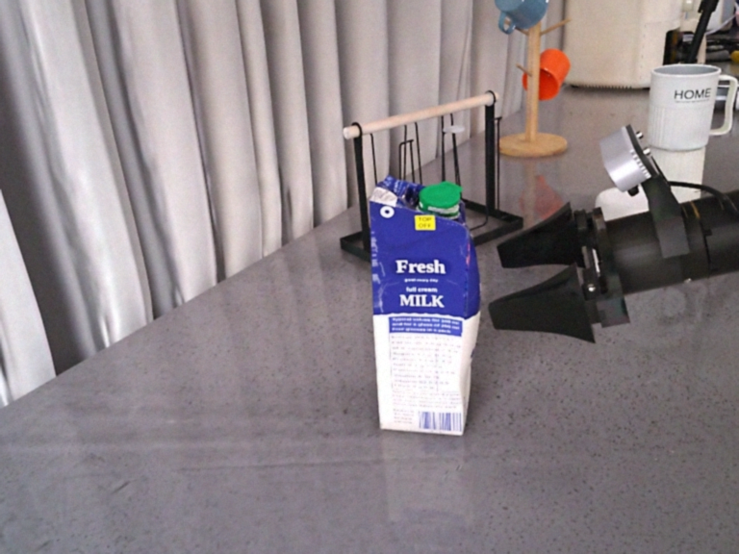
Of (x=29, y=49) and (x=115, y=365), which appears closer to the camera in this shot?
(x=29, y=49)

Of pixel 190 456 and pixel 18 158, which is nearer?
pixel 190 456

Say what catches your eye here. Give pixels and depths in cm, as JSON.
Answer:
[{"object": "wooden cup tree", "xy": [522, 144], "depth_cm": 128.6}, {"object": "black cup rack", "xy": [438, 110], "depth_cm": 86.7}, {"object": "white ribbed cup", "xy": [689, 118], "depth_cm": 86.6}]

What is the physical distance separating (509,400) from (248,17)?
20.76 inches

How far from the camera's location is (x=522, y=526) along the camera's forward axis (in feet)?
1.534

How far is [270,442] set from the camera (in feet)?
1.864

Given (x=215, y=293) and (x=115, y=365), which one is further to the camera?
(x=215, y=293)

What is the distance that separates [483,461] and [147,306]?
16.79 inches

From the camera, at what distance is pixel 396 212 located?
49.1 cm

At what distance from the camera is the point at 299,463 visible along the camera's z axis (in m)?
0.543

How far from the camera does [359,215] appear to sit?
1.041 meters

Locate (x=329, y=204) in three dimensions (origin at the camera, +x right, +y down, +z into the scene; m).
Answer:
(-0.061, -0.111, 1.044)

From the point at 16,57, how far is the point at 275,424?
411mm

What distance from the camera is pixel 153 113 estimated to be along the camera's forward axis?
0.733 m

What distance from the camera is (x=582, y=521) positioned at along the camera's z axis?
1.534 feet

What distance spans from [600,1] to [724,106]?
414 mm

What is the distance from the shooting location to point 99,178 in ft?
2.215

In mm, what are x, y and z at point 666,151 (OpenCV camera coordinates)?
(388, -164, 897)
